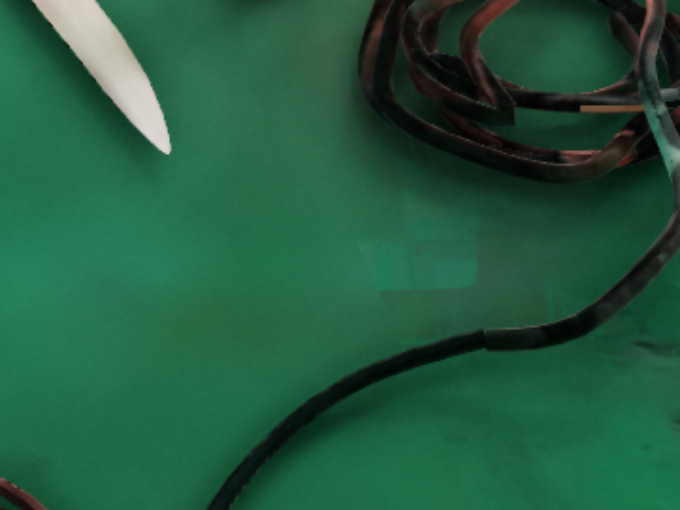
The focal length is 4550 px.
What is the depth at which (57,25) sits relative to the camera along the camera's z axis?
134.0 cm

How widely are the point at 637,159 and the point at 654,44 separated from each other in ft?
0.109

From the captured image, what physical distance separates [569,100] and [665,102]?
27 millimetres

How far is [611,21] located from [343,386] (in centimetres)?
17.0

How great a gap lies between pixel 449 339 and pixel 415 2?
13.4cm

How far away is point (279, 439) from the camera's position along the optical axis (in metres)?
1.226

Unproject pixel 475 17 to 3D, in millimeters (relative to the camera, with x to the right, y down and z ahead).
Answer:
(39, -69, 1314)

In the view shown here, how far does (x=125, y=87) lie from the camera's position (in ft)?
4.334

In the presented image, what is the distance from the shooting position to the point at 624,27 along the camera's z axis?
133.9 centimetres

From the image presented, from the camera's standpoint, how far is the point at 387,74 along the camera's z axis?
1316mm

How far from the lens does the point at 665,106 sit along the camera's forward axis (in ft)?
4.212

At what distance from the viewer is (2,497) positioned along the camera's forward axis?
1209 millimetres

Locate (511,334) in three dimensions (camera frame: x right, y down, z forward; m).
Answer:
(0.046, 0.021, 1.234)

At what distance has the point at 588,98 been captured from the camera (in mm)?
1296

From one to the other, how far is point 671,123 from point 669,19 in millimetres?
72

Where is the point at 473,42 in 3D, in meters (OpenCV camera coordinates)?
(0.038, -0.061, 1.307)

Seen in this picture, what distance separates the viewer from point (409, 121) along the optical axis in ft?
4.269
